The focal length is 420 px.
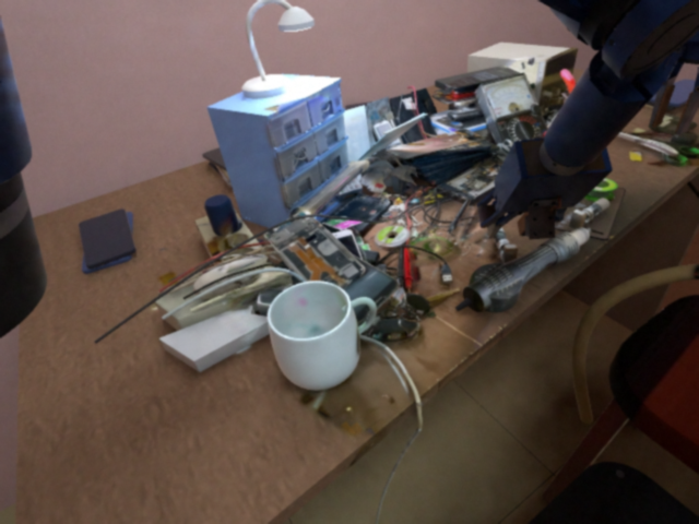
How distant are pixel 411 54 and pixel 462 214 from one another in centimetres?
68.3

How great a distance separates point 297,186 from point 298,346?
0.325m

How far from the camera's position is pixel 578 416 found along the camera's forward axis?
1.162 metres

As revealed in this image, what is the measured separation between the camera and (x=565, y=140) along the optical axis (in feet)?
1.114

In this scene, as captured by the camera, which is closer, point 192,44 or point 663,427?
point 663,427

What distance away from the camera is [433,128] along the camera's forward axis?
2.831ft

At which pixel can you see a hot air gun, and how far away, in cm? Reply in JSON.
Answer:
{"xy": [502, 277], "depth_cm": 50.5}

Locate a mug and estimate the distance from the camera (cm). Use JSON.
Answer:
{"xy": [314, 348], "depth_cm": 39.6}

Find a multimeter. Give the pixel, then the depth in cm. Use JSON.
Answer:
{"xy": [516, 112], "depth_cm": 80.5}

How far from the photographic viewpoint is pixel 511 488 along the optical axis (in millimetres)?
1036

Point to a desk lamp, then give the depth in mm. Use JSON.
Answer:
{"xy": [260, 91], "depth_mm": 619}

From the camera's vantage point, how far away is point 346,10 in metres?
0.986

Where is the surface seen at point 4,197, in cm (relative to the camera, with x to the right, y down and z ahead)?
(-8.8, -1.7, 10.7)

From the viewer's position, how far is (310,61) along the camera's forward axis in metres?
0.999

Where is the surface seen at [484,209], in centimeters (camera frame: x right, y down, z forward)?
(16.6, -6.5, 51.5)

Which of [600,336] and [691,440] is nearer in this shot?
[691,440]

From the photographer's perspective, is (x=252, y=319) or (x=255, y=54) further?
(x=255, y=54)

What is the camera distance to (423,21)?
1111 millimetres

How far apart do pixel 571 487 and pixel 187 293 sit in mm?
675

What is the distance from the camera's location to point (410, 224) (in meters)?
0.657

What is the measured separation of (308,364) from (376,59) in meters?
0.934
